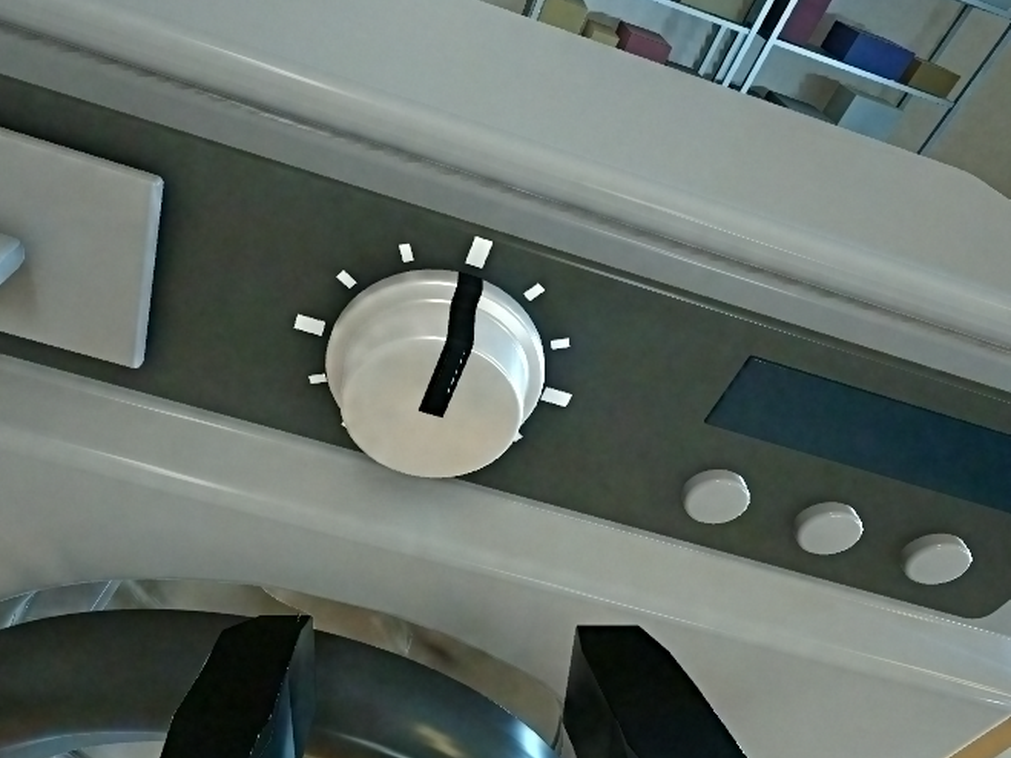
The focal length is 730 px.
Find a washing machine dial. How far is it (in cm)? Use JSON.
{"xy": [459, 341], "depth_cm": 14.5}
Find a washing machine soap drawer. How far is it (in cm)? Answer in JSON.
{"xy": [48, 280], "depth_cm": 16.1}
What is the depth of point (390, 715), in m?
0.196
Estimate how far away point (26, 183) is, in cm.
14.8
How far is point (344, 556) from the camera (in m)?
0.189
